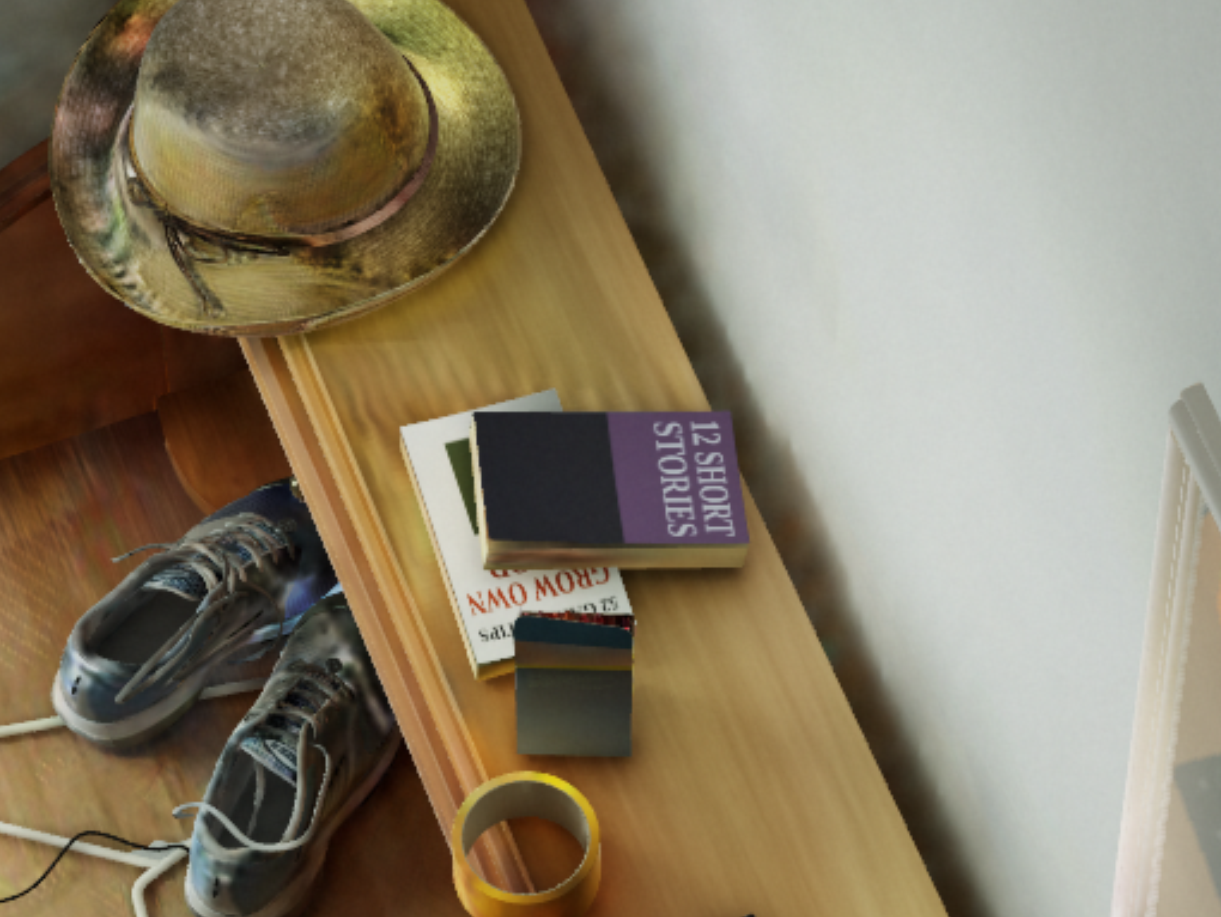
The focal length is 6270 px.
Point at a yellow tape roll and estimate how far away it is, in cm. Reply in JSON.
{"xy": [496, 793], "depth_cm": 385.4}
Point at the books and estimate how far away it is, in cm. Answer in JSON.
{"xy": [690, 501], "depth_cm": 395.9}
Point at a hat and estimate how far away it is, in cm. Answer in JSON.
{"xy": [219, 190], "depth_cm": 402.9}
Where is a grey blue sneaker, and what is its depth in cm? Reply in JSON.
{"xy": [254, 571], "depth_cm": 435.5}
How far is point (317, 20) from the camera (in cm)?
403.3
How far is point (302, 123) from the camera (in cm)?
400.0
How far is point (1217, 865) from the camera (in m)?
3.217
